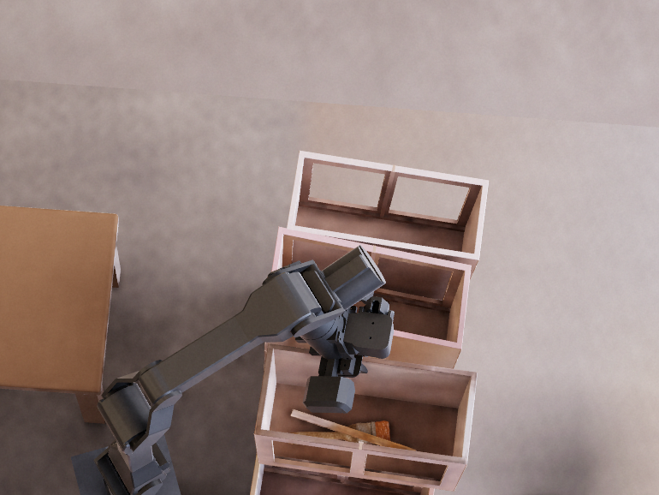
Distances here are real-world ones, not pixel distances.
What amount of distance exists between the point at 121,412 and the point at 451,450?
0.523 meters

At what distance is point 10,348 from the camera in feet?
8.367

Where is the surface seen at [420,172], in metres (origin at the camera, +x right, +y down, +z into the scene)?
(0.130, -0.107, 2.328)

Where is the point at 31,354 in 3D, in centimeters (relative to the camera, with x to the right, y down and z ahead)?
(-46.8, 16.7, 255.0)

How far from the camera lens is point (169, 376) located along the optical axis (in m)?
1.936

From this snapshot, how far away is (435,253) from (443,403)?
210mm

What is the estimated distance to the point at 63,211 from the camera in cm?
263.3

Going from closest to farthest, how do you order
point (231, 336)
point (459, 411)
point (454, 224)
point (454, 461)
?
1. point (231, 336)
2. point (454, 461)
3. point (459, 411)
4. point (454, 224)

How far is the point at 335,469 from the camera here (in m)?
2.251

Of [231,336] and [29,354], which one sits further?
[29,354]

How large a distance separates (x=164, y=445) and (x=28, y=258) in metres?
0.422

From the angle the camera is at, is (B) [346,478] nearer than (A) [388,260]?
No

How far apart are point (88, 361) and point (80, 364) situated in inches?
0.50

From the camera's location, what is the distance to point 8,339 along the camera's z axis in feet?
8.383

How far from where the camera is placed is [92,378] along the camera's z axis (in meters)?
2.543

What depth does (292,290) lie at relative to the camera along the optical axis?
6.338ft

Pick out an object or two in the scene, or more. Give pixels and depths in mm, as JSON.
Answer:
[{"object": "low stool", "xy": [3, 320], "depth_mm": 2565}]

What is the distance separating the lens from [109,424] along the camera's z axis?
1.996m
